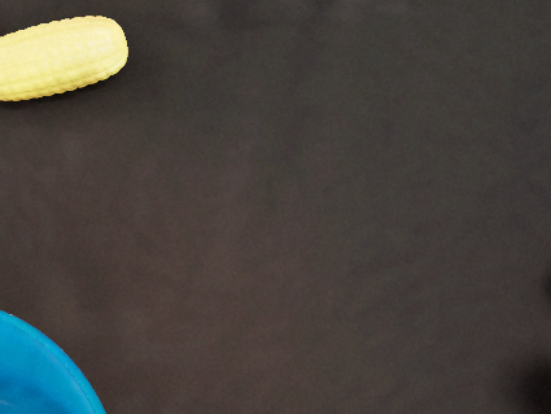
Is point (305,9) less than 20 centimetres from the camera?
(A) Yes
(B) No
B
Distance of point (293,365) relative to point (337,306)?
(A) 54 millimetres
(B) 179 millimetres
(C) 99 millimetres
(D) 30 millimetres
D
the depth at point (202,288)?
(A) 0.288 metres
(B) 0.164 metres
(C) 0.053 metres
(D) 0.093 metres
A
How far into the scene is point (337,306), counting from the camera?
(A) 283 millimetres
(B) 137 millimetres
A
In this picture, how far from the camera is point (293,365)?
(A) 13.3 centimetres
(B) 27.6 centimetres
B
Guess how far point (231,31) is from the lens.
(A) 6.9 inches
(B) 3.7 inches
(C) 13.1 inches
C
